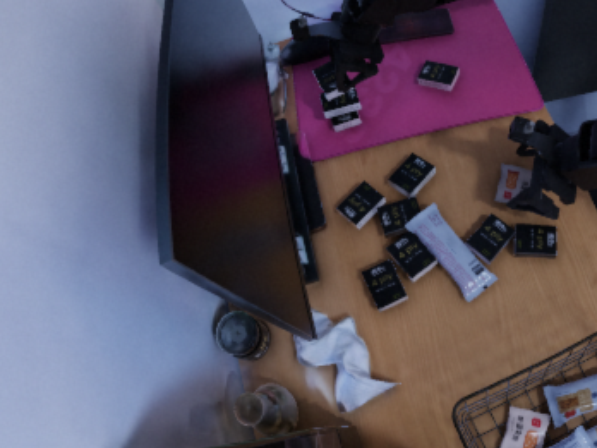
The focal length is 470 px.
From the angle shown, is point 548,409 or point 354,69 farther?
point 354,69

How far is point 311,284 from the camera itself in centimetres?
72.4

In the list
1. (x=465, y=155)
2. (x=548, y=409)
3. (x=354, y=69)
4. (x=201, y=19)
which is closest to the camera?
(x=201, y=19)

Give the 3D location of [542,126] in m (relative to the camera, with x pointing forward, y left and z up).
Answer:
(0.597, -0.343, 0.150)

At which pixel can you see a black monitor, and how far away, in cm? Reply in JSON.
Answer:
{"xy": [234, 177], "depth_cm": 47.1}

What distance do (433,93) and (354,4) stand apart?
246 mm

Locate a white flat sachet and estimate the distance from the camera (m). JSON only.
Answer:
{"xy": [520, 421], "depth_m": 0.533}

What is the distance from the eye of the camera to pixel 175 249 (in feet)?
1.004

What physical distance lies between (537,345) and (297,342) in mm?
350

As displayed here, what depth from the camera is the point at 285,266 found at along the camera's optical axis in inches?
21.91

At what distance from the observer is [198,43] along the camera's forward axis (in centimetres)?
46.5

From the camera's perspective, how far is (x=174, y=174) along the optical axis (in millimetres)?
337

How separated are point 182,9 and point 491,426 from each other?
0.638 m

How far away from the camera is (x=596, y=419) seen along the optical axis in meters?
0.507

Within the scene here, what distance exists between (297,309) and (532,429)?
35.4 centimetres

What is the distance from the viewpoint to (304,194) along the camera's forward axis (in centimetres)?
77.8

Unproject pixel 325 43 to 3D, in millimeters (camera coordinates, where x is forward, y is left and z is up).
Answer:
(876, -38, 353)

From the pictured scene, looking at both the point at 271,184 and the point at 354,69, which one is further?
the point at 354,69

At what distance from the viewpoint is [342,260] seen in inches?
28.45
